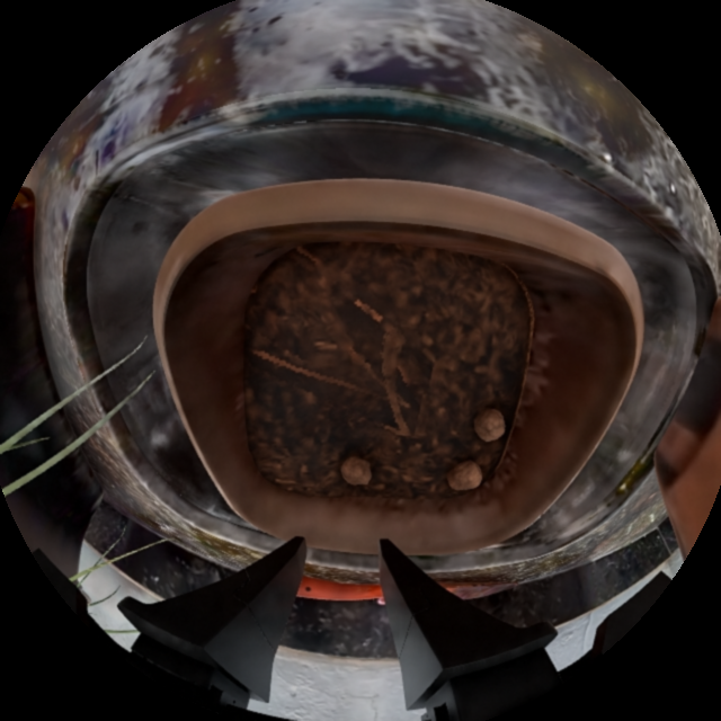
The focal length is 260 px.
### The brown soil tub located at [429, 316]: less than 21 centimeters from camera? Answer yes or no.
yes

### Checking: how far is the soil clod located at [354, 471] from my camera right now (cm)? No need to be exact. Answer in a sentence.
The soil clod located at [354, 471] sits about 16 centimeters away.

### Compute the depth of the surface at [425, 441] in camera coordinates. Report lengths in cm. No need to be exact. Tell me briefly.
16 centimeters.

